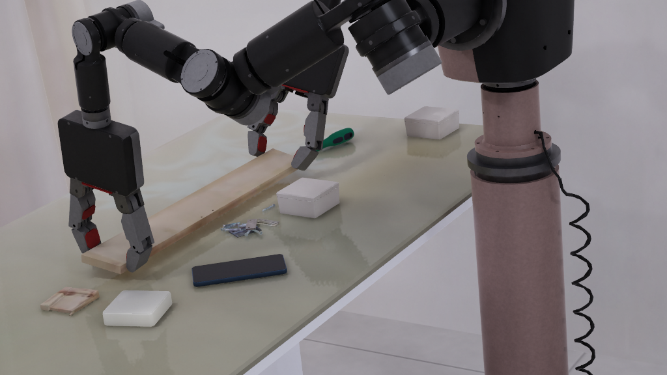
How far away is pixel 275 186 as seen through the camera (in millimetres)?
2706

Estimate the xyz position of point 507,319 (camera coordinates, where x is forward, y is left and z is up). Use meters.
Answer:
(2.428, -0.312, -0.237)

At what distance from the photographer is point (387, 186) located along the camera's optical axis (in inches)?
103.93

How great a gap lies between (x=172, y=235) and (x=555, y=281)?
690 mm

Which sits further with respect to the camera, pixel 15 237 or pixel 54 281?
pixel 15 237

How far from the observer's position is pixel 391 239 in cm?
238.3

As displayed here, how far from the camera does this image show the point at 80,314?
2.215 meters

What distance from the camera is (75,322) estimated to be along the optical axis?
2.186 m

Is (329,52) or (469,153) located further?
(469,153)

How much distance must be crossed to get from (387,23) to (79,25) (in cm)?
51.9

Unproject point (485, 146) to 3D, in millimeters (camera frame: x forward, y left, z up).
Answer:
(2368, -266, 72)

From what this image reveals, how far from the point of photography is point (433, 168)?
2.713 meters

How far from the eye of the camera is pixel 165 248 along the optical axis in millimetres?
2451

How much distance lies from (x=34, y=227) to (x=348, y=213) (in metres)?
0.618

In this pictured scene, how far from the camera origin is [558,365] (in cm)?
247.3

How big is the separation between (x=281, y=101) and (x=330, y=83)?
131 mm

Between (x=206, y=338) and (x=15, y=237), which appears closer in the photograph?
(x=206, y=338)
